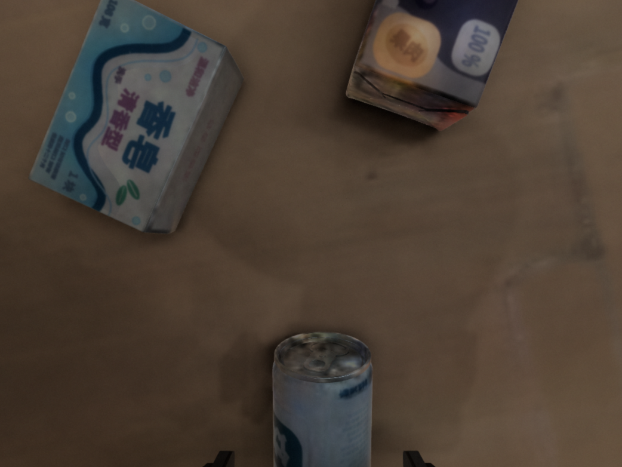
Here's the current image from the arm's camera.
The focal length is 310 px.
What is the depth value of point (458, 65), in cm? A rough figure will do.

13 cm

Give me the depth of the purple juice box at pixel (449, 32). Measure in cm. A rough figure will do.

13 cm

From the camera, how far is point (62, 213), in cm? A rough figure will do.

18 cm

So how far away from us is point (605, 157) in this picture, in cm? A rough figure will do.

17 cm

Please report the distance between the lens and point (57, 430). Measure in cm. A rough figure will do.

20 cm

Tell me if point (261, 48) is beyond 40 cm from the camera. Yes or no?

no

Give the depth of point (51, 409) relative to the camera. Measure in cm. A rough figure will do.

20 cm

